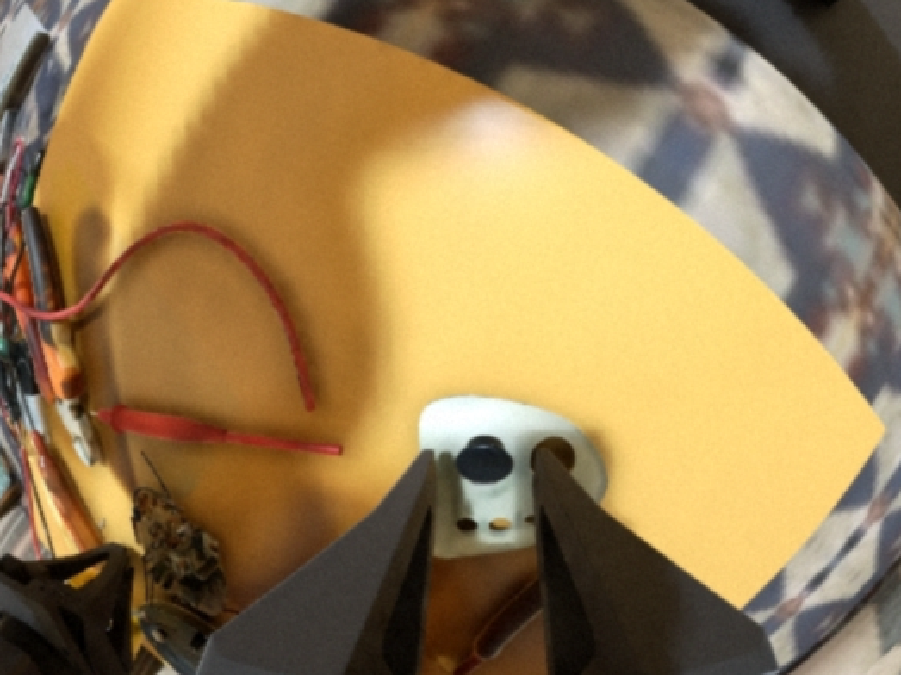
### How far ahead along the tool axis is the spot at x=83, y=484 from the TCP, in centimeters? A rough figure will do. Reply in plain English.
Moving straight along its axis, the tool tip reaches the level of the spot at x=83, y=484 after 3cm.

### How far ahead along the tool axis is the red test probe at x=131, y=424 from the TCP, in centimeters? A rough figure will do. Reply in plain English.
Moving straight along its axis, the tool tip reaches the level of the red test probe at x=131, y=424 after 2cm.

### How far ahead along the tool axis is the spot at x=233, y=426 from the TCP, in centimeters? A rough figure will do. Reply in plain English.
Moving straight along its axis, the tool tip reaches the level of the spot at x=233, y=426 after 3cm.

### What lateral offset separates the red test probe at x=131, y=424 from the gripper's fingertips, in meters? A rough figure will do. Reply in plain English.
The side-to-side move that centers the gripper on the red test probe at x=131, y=424 is 0.15m to the left.

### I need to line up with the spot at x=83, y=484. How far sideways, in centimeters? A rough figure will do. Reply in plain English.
The off-center distance of the spot at x=83, y=484 from the gripper centerline is 25cm to the left.

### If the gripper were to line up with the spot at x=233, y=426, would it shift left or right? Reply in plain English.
Aligning the TCP with the spot at x=233, y=426 requires a shift to the left.

